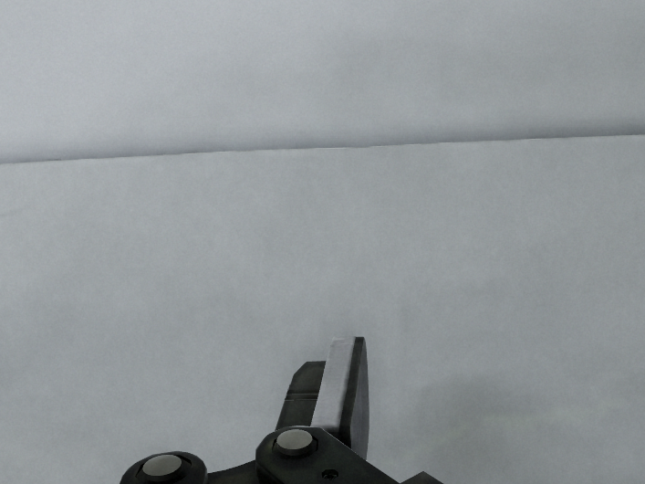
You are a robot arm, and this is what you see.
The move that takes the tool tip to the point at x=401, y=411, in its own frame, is 0.036 m to the left, 0.028 m down and 0.017 m forward.
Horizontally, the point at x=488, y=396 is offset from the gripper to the left.
